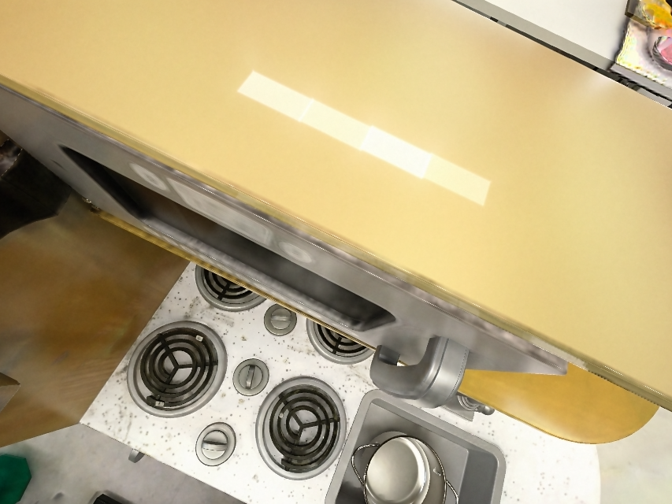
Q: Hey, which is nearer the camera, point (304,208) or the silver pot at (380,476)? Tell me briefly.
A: Point (304,208), I think.
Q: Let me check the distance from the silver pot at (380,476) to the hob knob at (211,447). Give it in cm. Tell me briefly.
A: Roughly 28.2 centimetres in a straight line.
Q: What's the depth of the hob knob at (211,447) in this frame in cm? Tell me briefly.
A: Looks like 40.9 centimetres.
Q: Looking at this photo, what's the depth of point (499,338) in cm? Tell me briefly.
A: I'd estimate 11.7 centimetres.
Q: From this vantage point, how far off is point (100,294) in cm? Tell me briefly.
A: Approximately 33.4 centimetres.
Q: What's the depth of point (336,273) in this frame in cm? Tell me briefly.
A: Depth: 13.3 centimetres.
